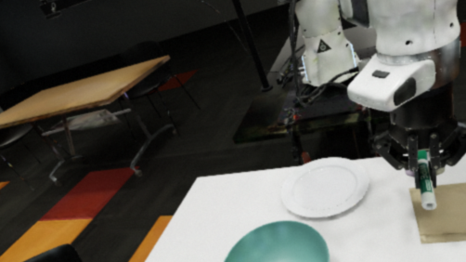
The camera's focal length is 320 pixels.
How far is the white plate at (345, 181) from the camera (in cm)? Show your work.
Real size ≈ 18.5 cm
Opposite edges: (281, 198), (368, 176)
Size in pixels = sqrt((368 - 281)^2 + (198 - 176)^2) = 90 px
Distance from the camera = focal length * real size / size in pixels = 320 * 18.5 / 90 = 65.8 cm
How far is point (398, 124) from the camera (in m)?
0.412
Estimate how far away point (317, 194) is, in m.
0.671
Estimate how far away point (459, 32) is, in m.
0.337
